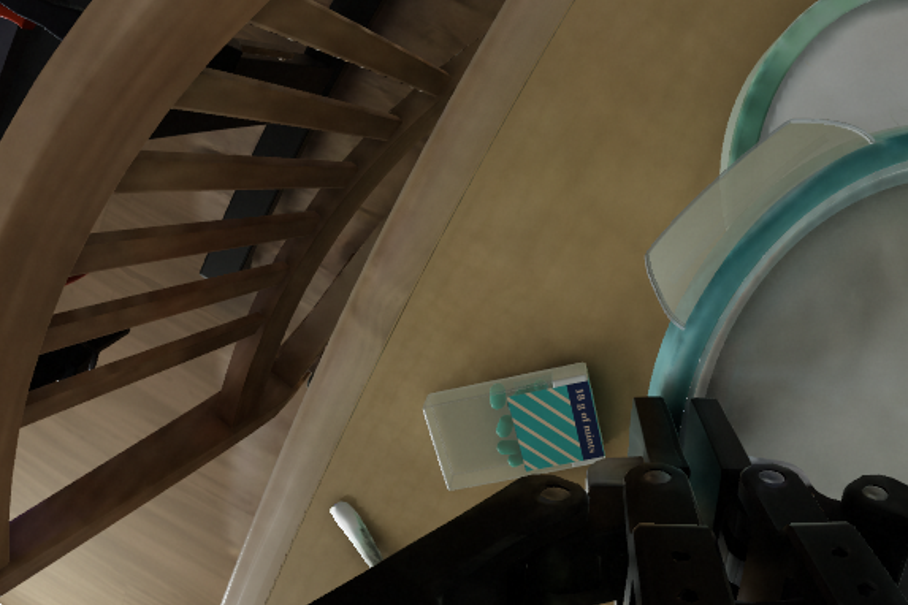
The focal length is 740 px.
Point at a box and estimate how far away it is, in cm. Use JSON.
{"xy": [482, 436], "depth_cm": 31.7}
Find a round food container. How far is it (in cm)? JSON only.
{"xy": [780, 60], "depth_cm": 20.8}
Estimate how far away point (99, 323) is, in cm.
32.1
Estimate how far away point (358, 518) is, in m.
0.35
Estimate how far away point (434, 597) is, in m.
0.09
